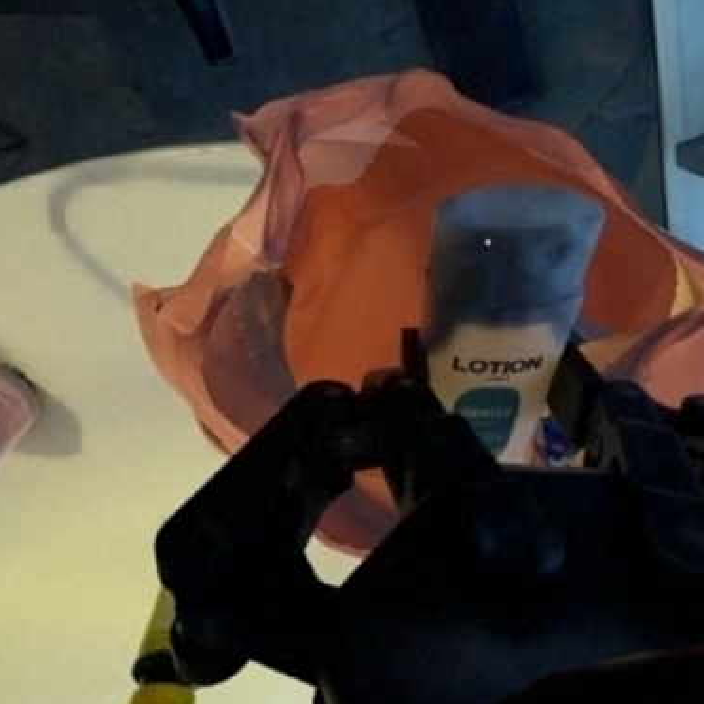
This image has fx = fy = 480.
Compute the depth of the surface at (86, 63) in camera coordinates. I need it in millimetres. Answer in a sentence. From the lens, the surface at (86, 63) is about 1111 millimetres away.
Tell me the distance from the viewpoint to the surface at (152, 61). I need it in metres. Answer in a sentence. Seen from the camera, the surface at (152, 61) lies at a depth of 1.103 metres.
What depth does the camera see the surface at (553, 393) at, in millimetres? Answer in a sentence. The estimated depth of the surface at (553, 393) from the camera is 151 millimetres.
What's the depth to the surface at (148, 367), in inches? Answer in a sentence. The surface at (148, 367) is at a depth of 11.6 inches.
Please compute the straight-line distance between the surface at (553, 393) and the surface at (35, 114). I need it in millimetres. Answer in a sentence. The distance from the surface at (553, 393) to the surface at (35, 114) is 1454 millimetres.
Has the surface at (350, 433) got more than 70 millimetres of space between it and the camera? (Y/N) Y
